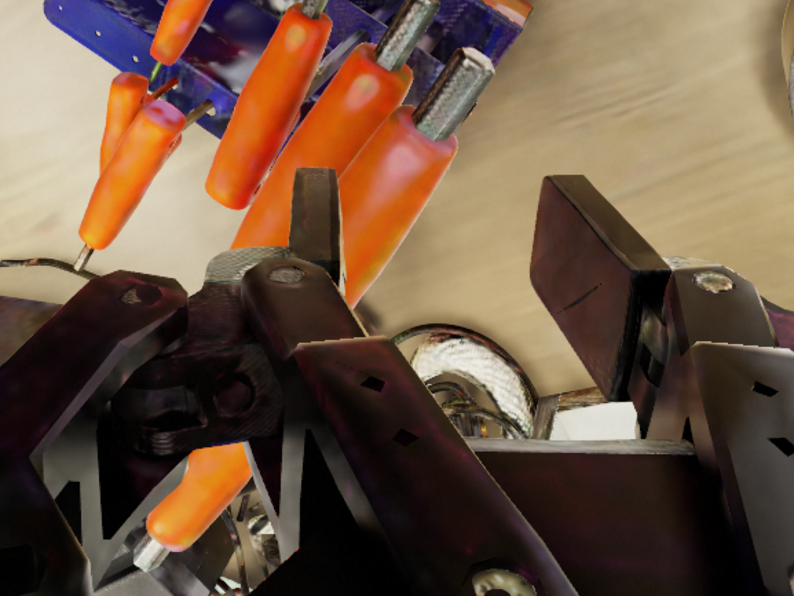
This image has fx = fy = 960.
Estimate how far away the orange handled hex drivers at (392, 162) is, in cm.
24.0
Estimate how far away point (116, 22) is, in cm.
43.8
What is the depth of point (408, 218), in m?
0.24
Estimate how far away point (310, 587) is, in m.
0.08
